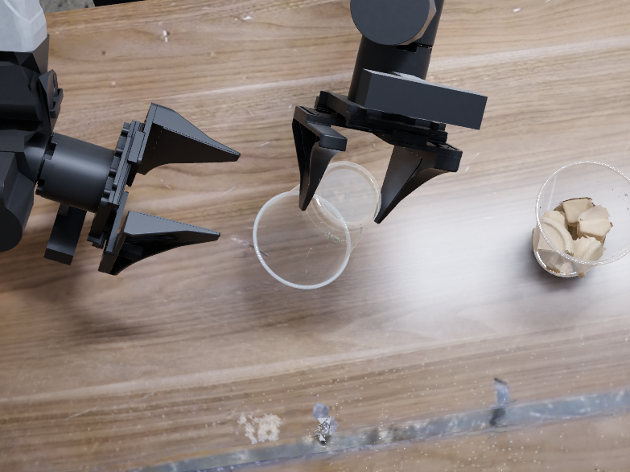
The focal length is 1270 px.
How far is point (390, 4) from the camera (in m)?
0.903
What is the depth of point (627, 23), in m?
1.278
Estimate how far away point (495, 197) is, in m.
1.232
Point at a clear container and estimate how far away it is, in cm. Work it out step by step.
Location: (564, 183)
Endpoints: (563, 165), (603, 264)
Size in the image = √((603 − 563)² + (264 − 165)²) = 107 px
Actual size ≈ 9.4 cm
Distance from the camera = focal length × actual size ÷ size in the image = 1270 × 9.4 ÷ 107 = 111.6 cm
